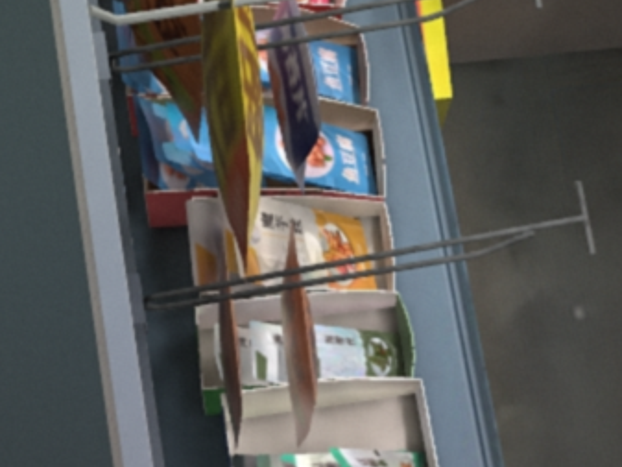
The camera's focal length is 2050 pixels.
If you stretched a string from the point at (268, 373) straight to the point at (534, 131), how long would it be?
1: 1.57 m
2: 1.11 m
2
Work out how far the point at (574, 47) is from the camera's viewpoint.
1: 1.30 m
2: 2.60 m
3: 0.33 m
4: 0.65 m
2
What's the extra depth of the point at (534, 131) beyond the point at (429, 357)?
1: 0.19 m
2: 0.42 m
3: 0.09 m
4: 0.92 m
4
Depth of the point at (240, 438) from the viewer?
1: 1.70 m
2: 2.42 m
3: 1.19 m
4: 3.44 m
1
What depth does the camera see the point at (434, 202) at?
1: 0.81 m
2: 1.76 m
2
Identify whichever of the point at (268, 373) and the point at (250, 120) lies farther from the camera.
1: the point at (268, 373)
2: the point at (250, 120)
1
